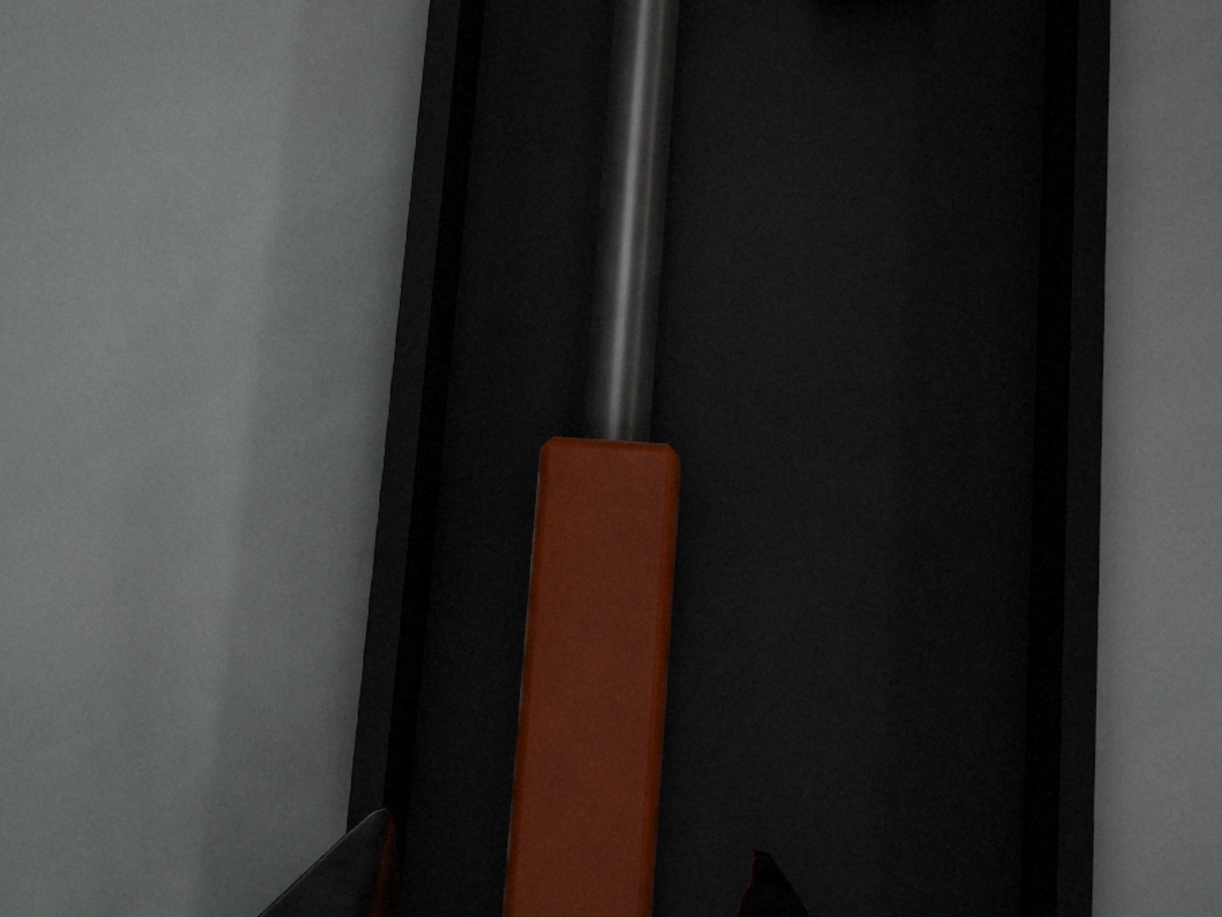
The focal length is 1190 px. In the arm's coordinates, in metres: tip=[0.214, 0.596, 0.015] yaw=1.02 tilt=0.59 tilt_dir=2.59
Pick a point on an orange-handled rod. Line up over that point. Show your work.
Orange-handled rod: at (621, 581)
Spot straight below the gripper: (589, 835)
Offset right in the image ~ 0.002 m
Offset up in the image ~ 0.027 m
Image right, in the arm's axes = (cos(yaw), sin(yaw)) = (cos(1.02), sin(1.02)) = (0.523, 0.852)
Image up, in the arm's axes = (-sin(yaw), cos(yaw)) = (-0.852, 0.523)
Move = offset right * image right + offset up * image up = 0.002 * (0.523, 0.852) + 0.027 * (-0.852, 0.523) = (-0.022, 0.016) m
Target = tip + move = (0.214, 0.596) + (-0.022, 0.016) = (0.192, 0.612) m
Distance to move = sqrt((-0.022)**2 + 0.016**2) = 0.027 m
Already lined up (within 0.02 m)? 0.027 >= 0.02, so no
